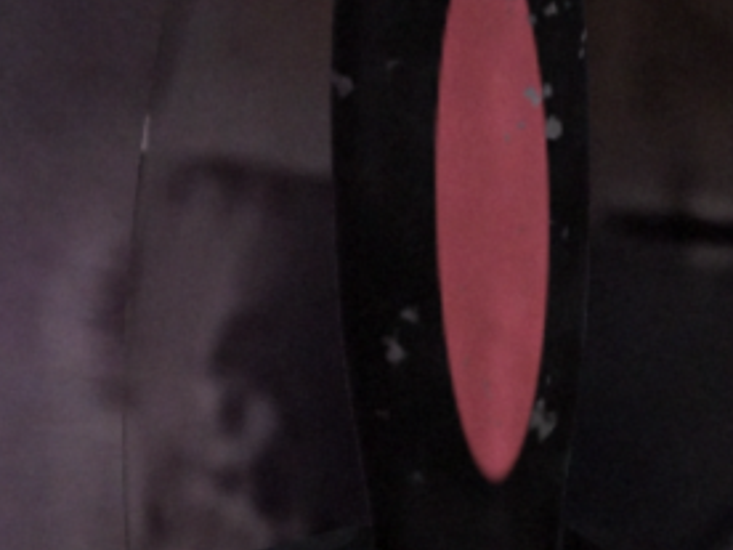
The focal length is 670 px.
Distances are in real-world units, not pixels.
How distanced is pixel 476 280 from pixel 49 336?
9.9 cm

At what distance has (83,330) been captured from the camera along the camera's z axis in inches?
5.21

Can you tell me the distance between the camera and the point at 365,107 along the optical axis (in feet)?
0.209

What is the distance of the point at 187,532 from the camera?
134 mm

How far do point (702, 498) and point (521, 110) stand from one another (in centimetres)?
8.7

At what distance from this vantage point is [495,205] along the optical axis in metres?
0.060

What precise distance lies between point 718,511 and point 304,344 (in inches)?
3.39

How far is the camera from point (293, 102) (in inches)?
5.39

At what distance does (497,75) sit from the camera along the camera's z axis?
0.060 meters

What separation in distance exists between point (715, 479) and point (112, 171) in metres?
0.138

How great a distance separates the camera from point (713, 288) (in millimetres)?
110

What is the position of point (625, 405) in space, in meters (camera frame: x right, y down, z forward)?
(0.047, 0.024, 0.113)

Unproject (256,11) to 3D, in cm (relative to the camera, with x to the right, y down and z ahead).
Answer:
(-2.6, -5.9, 14.2)

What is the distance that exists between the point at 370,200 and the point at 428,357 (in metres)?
0.016

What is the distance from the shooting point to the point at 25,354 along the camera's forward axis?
11.9 cm

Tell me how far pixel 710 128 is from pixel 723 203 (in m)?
0.015

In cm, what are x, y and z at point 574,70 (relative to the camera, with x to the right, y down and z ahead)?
(2.0, -2.1, 6.2)

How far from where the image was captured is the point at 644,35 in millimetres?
119
